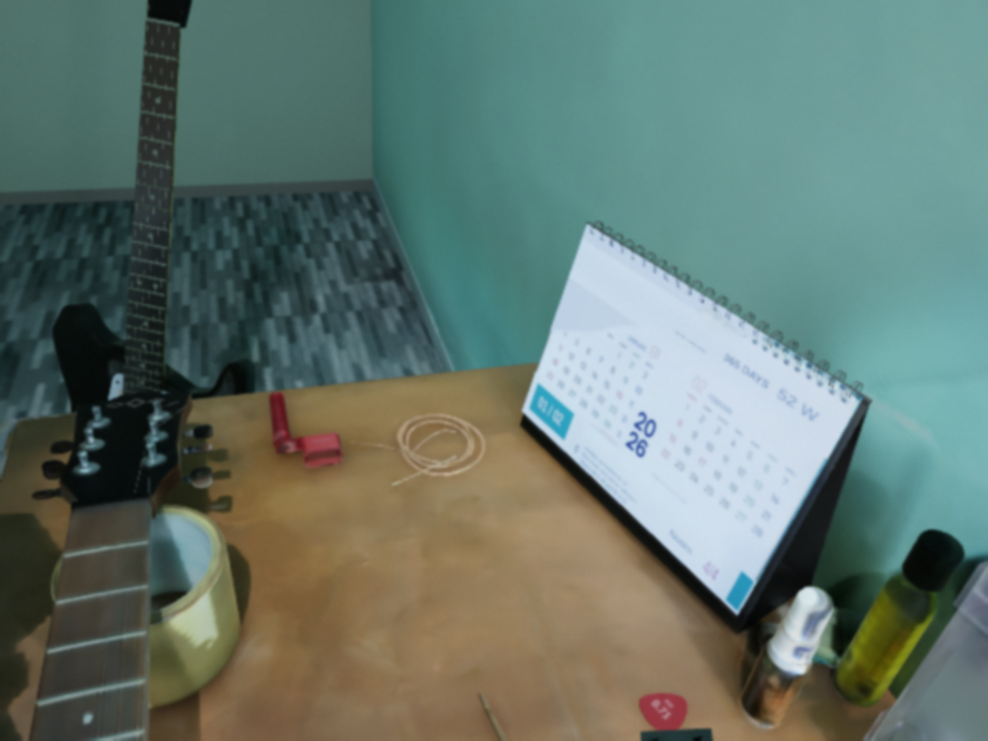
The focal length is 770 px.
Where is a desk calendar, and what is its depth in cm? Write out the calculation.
Location: (633, 355)
Edge pixels: (545, 345), (829, 527)
Span in pixels = √((829 − 545)² + (527 − 345)²) = 337 px
Real span ≈ 25.3 cm
Depth = focal length × real span / span in pixels = 770 × 25.3 / 337 = 57.8 cm
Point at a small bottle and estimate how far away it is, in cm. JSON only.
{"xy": [791, 672], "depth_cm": 44.0}
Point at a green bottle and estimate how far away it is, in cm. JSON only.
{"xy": [869, 655], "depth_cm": 46.6}
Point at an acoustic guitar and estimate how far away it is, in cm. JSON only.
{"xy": [74, 670], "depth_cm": 36.3}
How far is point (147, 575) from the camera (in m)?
0.410
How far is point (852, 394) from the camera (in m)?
0.445
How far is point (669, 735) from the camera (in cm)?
29.8
